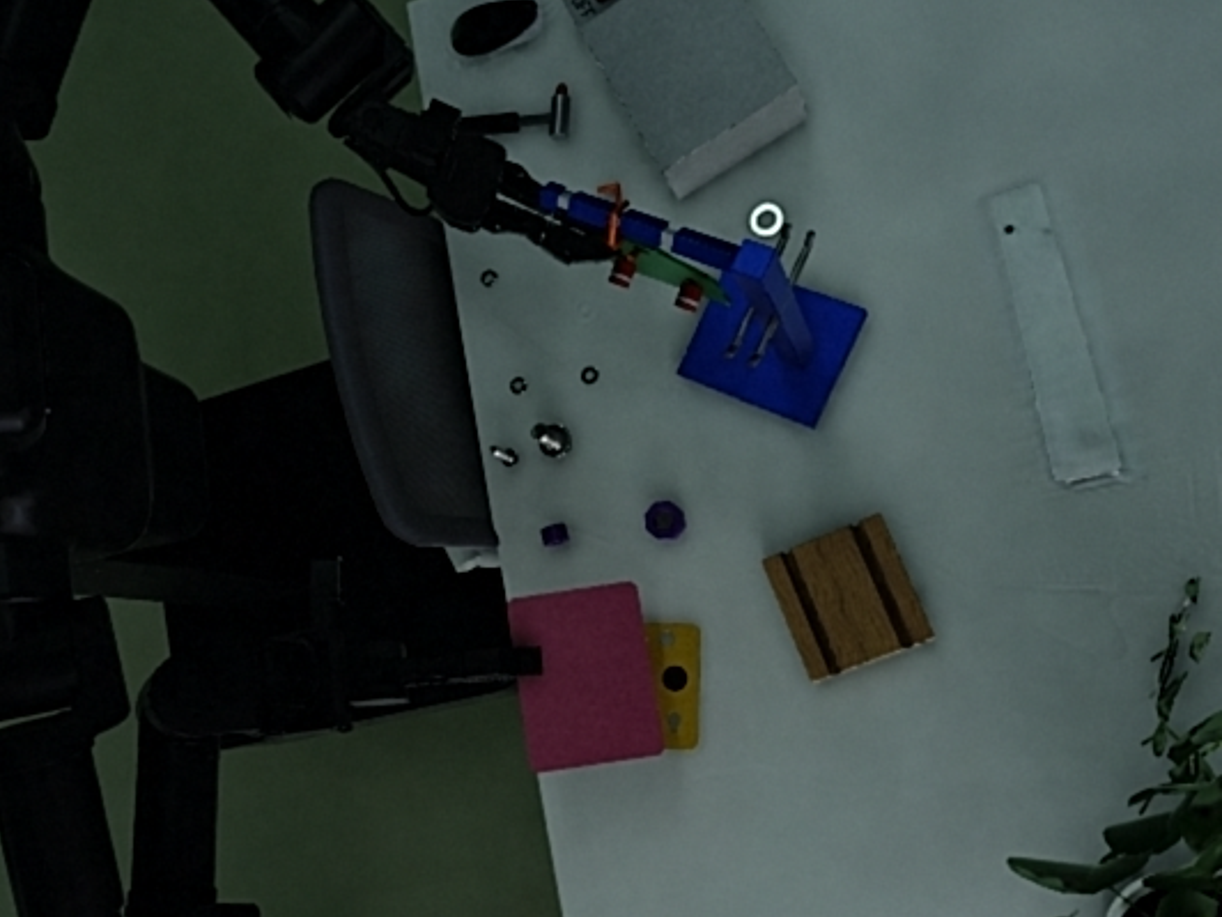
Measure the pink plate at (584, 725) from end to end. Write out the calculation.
Real size ≈ 17.1 cm
Endpoints: (572, 588), (598, 764)
Size in pixels = √((598 - 572)² + (764 - 588)²) = 178 px
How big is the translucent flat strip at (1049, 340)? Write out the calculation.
Real size ≈ 29.7 cm
Endpoints: (1007, 191), (1089, 477)
Size in pixels = √((1089 - 1007)² + (477 - 191)²) = 298 px
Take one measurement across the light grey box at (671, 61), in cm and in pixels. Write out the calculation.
Real size ≈ 15.6 cm
Endpoints: (617, 96), (751, 11)
Size in pixels = √((751 - 617)² + (96 - 11)²) = 159 px
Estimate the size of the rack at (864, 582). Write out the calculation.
Real size ≈ 13.1 cm
Endpoints: (822, 535), (873, 661)
Size in pixels = √((873 - 822)² + (661 - 535)²) = 136 px
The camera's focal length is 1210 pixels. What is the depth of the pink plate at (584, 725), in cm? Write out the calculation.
Depth = focal length · real size / size in pixels = 1210 · 17.1 / 178 = 116.2 cm
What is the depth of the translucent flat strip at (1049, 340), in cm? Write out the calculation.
Depth = focal length · real size / size in pixels = 1210 · 29.7 / 298 = 120.6 cm
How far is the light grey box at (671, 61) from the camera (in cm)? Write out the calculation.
Depth = focal length · real size / size in pixels = 1210 · 15.6 / 159 = 118.7 cm
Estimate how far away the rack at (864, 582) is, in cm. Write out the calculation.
Depth = focal length · real size / size in pixels = 1210 · 13.1 / 136 = 116.6 cm
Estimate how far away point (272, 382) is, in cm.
197.9
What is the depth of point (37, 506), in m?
0.99
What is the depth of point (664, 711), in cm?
125.8
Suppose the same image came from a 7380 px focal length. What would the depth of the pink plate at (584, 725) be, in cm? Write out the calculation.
Depth = focal length · real size / size in pixels = 7380 · 17.1 / 178 = 709.0 cm
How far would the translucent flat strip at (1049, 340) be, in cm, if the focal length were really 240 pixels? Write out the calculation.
Depth = focal length · real size / size in pixels = 240 · 29.7 / 298 = 23.9 cm
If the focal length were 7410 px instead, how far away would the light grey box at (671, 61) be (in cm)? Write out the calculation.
Depth = focal length · real size / size in pixels = 7410 · 15.6 / 159 = 727.0 cm
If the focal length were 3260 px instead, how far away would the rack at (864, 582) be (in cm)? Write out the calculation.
Depth = focal length · real size / size in pixels = 3260 · 13.1 / 136 = 314.0 cm
